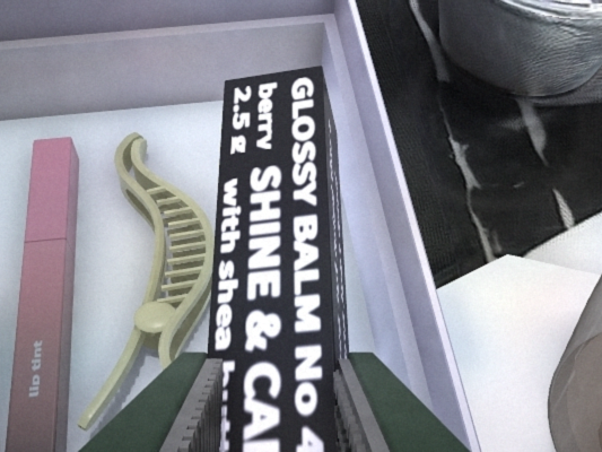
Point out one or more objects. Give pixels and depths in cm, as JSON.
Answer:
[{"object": "pink lip gloss tube", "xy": [58, 181], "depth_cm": 24.0}]

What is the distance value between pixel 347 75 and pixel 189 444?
0.580ft

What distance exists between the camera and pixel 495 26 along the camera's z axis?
25.7cm

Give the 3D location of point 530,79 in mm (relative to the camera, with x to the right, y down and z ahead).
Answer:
(86, -55, 275)

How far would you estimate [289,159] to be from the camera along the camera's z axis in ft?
0.52

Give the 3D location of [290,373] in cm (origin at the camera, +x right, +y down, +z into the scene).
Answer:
(-0.2, 2.6, 13.0)

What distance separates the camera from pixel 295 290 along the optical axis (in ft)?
0.46

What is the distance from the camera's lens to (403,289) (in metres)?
0.20

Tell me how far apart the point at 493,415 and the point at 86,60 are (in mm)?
177

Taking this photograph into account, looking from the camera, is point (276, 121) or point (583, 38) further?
point (583, 38)

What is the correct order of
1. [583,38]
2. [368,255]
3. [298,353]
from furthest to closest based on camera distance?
[583,38] → [368,255] → [298,353]

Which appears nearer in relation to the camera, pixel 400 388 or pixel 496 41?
pixel 400 388

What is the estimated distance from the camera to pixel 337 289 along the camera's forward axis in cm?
14.7

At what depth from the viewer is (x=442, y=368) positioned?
16.6cm

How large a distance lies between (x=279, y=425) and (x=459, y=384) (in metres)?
0.05

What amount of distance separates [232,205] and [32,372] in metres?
0.09

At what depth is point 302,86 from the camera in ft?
0.56

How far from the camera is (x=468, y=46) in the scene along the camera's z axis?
10.89 inches
